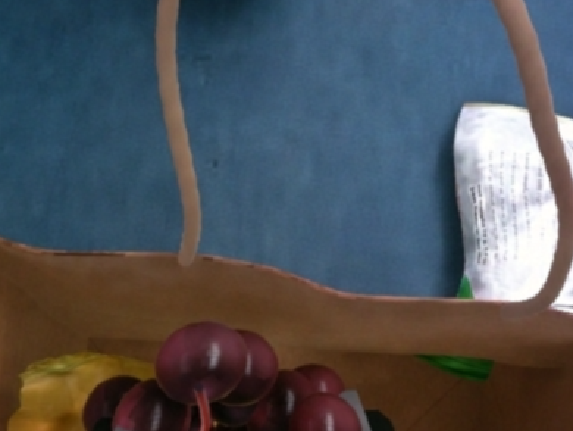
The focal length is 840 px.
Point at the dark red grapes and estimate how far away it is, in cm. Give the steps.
Location: (275, 424)
Edge pixels: (82, 408), (353, 408)
Span in the image = 353 - 82 = 271 px
Real span ≈ 6.6 cm
Distance from the camera = focal length * real span / span in the image = 840 * 6.6 / 271 = 20.5 cm
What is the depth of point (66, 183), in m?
0.464
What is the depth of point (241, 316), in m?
0.298
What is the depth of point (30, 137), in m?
0.470
